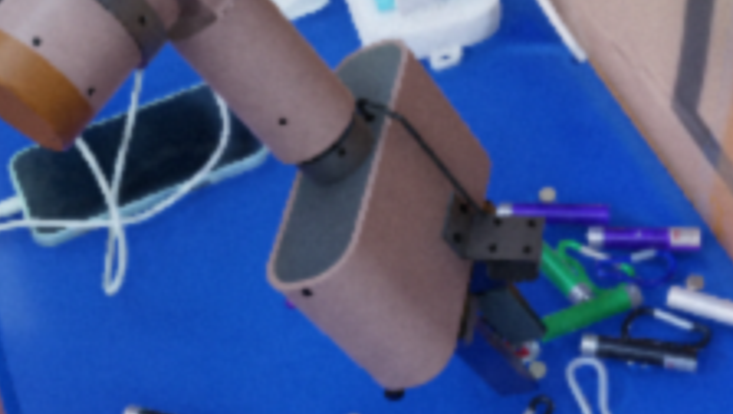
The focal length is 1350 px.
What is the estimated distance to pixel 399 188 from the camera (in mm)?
592

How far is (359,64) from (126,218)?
0.221 m

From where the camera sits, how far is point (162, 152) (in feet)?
2.741

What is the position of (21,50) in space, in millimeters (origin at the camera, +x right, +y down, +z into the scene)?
(-122, -56, 482)

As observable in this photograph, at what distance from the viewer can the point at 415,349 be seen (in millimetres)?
588

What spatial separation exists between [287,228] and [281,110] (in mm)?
59

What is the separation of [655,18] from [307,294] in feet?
1.018

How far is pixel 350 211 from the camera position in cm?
57.2

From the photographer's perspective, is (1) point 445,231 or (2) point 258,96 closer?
(2) point 258,96

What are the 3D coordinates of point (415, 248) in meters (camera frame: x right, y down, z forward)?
(0.022, 0.018, 0.593)

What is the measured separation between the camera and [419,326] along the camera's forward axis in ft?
1.919

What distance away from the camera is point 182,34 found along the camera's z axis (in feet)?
1.769

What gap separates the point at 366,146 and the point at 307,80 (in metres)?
0.047

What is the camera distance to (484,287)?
0.683 meters

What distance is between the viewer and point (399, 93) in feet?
2.002

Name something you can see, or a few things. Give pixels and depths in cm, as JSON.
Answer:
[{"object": "white laser pointer", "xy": [705, 307], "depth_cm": 73.6}]
